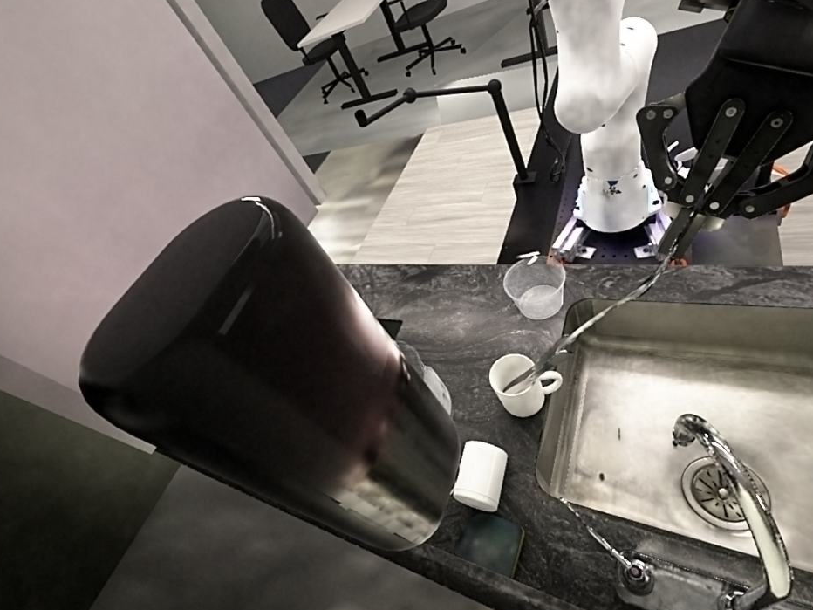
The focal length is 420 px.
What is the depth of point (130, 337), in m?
0.18
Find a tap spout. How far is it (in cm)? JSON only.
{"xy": [774, 567], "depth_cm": 30.6}
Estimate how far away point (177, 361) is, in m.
0.16
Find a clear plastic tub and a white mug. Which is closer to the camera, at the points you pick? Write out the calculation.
Clear plastic tub: pixel (530, 287), depth ≈ 89.4 cm
White mug: pixel (482, 496), depth ≈ 61.6 cm
Comparison: 61.6 < 89.4
Answer: white mug
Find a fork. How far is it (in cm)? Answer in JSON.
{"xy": [639, 292], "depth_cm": 35.0}
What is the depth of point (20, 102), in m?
0.29
